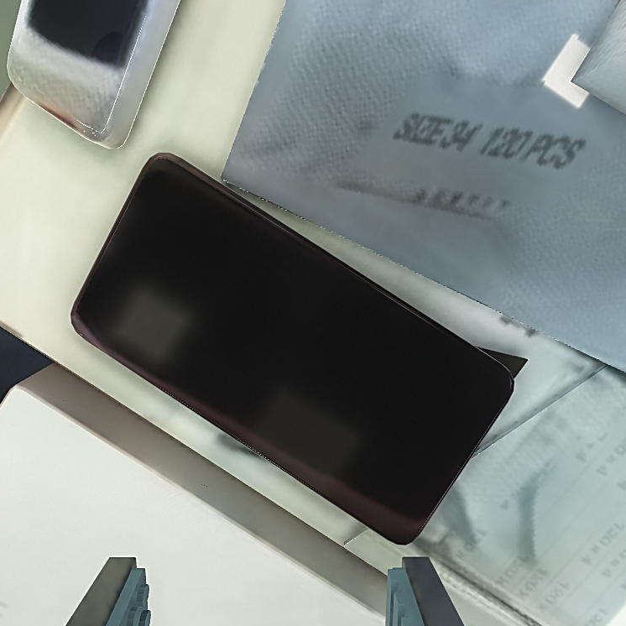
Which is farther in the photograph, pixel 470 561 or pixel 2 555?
pixel 470 561

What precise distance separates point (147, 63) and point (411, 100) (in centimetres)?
8.9

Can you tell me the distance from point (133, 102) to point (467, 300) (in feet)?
0.450

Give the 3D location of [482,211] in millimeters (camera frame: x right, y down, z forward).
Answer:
(60, -37, 143)

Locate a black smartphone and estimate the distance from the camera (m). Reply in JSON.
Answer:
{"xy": [404, 437], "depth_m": 0.149}

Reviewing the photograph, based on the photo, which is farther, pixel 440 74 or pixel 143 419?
pixel 143 419

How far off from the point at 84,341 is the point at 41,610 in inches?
4.08

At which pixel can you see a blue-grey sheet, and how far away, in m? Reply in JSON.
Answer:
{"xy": [386, 39], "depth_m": 0.128}

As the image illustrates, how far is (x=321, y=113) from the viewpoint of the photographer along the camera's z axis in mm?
132

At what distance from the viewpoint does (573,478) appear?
0.169 meters

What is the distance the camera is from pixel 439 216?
5.62 inches

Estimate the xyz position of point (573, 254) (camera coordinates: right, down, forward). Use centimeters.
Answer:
(9.4, -2.2, 14.8)

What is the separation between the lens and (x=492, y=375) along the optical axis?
0.475ft

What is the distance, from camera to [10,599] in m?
0.151

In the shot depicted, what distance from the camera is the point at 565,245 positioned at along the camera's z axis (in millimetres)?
147

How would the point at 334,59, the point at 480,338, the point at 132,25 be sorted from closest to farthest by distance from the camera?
the point at 132,25 → the point at 334,59 → the point at 480,338

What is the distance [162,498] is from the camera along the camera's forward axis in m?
0.144

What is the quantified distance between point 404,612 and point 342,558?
0.393ft

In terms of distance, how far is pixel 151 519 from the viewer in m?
0.146
